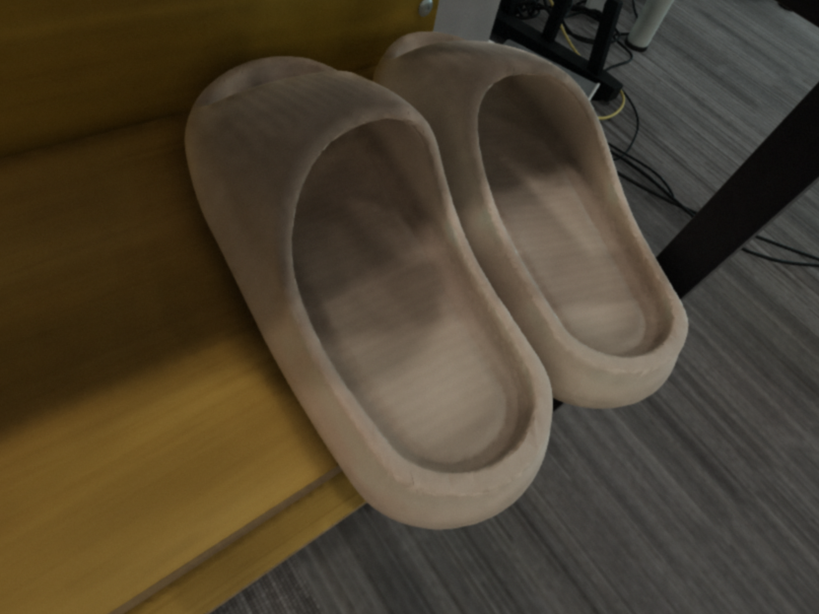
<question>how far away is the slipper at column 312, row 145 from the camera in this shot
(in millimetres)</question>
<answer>200 millimeters</answer>
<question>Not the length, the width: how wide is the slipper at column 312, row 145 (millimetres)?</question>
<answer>102 millimeters</answer>
